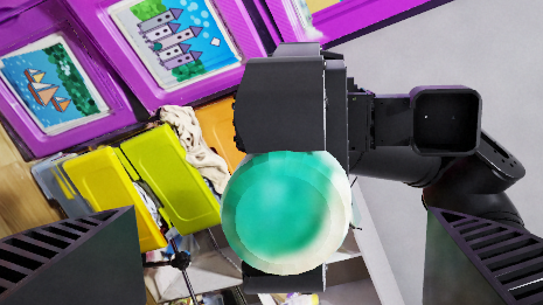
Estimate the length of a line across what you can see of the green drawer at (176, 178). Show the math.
Actual size ≈ 31.3 cm
Opposite edges: (145, 132), (209, 227)
Size in the image = √((209 - 145)² + (227 - 132)²) = 115 px
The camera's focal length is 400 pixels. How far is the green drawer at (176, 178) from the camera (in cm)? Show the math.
Depth = focal length × actual size / size in the image = 400 × 31.3 / 115 = 108.9 cm
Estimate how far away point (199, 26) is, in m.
0.92
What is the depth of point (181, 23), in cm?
91.6
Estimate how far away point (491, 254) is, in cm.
6.5
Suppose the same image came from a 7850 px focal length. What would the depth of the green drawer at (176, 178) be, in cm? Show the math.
Depth = focal length × actual size / size in the image = 7850 × 31.3 / 115 = 2136.6 cm
